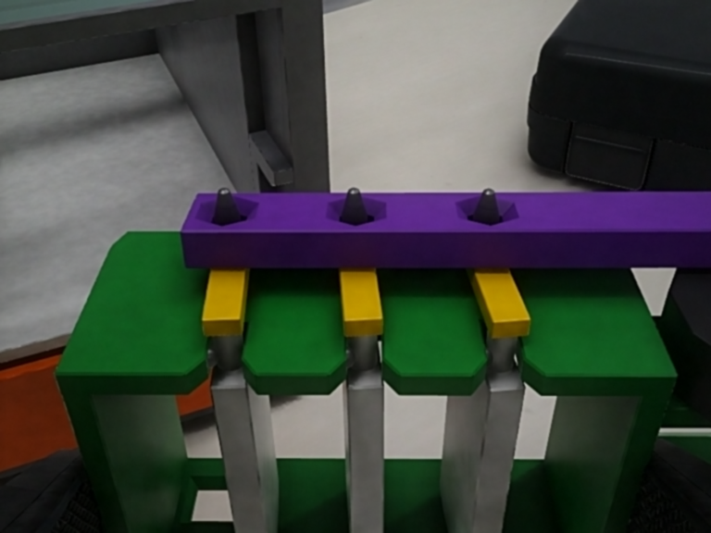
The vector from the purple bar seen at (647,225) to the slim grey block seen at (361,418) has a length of 46 mm.
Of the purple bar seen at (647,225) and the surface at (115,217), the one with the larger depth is the surface at (115,217).
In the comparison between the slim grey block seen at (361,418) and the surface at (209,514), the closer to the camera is the slim grey block seen at (361,418).
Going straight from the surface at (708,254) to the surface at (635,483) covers 33 mm.
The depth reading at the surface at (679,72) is 295 mm.
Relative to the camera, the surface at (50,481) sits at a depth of 104 mm.
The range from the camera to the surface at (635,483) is 111 mm.
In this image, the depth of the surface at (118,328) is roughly 106 mm.
